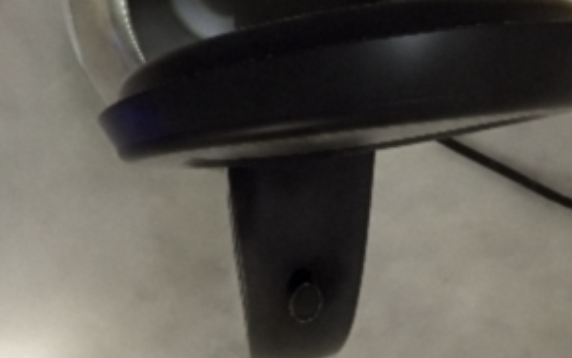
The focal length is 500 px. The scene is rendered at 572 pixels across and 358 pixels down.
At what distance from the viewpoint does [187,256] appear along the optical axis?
1.257 ft

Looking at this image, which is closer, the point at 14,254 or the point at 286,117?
the point at 286,117

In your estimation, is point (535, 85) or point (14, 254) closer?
point (535, 85)

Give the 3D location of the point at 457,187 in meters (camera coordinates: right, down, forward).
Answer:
(0.124, 0.009, 0.404)

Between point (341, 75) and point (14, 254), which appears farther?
point (14, 254)

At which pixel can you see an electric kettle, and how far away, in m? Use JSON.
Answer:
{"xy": [246, 73], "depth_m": 0.056}

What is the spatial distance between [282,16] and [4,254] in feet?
0.875

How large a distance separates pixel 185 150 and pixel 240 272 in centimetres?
8.4

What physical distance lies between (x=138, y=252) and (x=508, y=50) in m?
0.354

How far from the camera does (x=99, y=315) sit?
38.7cm

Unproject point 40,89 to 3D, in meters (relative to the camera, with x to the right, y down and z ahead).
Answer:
(-0.166, -0.060, 0.319)

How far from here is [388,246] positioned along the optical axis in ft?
1.354

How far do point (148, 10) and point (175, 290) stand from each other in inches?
8.58

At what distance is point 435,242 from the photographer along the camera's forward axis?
1.375 feet

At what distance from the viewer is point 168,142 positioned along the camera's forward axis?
2.57 inches

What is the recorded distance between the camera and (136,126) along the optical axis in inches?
2.66

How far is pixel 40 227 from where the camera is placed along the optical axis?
0.351 m

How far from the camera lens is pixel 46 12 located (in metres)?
0.305
